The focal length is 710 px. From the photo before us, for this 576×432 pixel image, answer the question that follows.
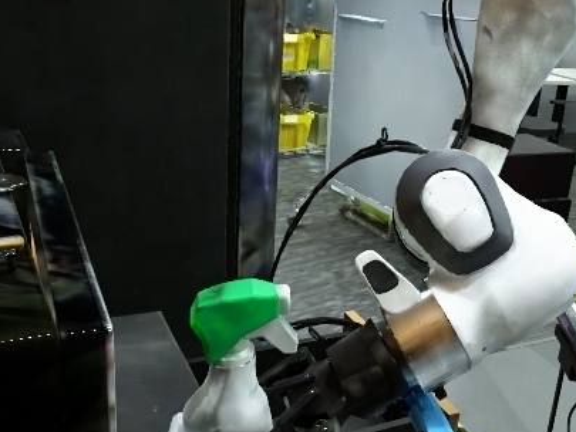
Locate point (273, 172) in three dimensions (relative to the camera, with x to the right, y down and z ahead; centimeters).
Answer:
(-2.1, -6.9, 115.3)

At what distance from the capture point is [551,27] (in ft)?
2.02

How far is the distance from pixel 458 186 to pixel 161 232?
2.094ft

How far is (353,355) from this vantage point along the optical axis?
0.58 m

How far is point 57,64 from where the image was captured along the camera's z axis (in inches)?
38.96

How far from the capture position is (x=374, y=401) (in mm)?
579

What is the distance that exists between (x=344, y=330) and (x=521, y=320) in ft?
2.43

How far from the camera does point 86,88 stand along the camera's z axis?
3.319ft

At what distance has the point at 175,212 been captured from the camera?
111.5cm

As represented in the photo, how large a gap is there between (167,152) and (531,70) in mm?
585

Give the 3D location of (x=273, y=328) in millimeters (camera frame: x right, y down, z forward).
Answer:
(-11, 91, 579)

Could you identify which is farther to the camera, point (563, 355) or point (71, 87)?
point (563, 355)

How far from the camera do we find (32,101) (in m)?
0.99

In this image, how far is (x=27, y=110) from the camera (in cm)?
99.7

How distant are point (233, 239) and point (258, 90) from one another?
0.25 metres

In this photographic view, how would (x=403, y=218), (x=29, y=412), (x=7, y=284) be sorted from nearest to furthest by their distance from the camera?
1. (x=29, y=412)
2. (x=7, y=284)
3. (x=403, y=218)

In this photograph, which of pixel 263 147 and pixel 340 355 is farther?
pixel 263 147
